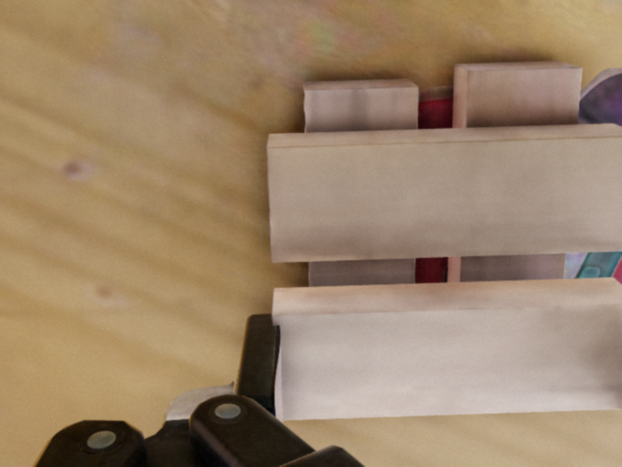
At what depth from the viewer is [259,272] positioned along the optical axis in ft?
0.616

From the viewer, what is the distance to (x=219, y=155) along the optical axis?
0.178 meters

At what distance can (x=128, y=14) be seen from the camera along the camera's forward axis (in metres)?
0.168

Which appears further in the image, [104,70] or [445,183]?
[104,70]

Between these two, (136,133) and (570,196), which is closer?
(570,196)

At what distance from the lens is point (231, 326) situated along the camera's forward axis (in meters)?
0.192

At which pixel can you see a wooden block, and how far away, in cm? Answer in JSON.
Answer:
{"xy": [556, 367], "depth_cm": 15.5}

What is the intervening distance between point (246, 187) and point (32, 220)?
0.174ft

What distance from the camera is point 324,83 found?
0.169m

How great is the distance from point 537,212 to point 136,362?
0.354 ft

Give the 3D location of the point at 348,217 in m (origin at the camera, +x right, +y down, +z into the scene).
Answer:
(0.008, -0.003, 0.152)

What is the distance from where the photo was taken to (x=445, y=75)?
0.173 metres

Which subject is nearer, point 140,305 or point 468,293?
point 468,293

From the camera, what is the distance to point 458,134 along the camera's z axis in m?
0.154

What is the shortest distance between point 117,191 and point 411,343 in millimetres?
80

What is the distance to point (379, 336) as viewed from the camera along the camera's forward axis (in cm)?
15.2

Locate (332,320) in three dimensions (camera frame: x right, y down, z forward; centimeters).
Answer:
(0.4, 1.8, 15.1)
